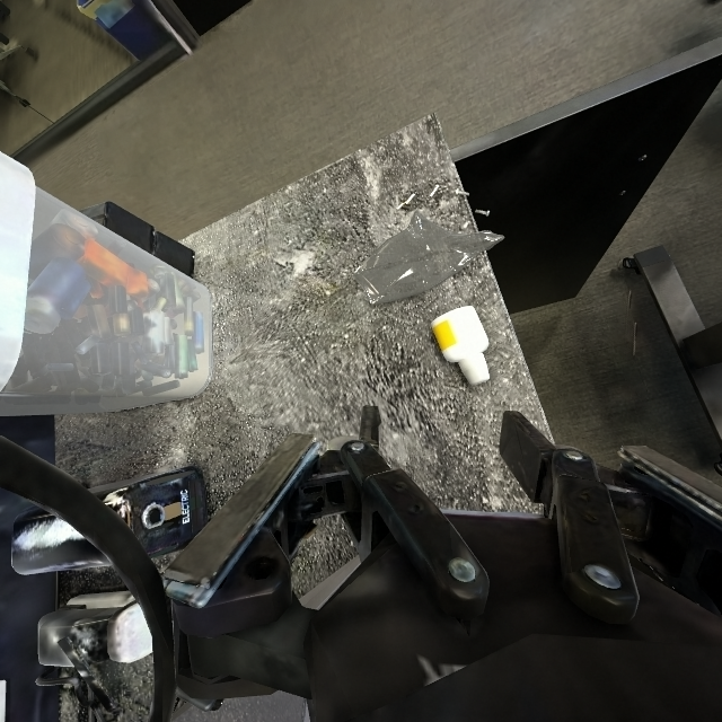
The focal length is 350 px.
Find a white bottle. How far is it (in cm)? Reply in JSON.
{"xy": [458, 343], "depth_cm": 31.4}
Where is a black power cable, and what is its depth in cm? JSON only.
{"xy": [94, 712], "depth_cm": 40.4}
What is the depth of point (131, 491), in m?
0.326
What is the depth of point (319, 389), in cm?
38.1
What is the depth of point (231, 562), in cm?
7.2
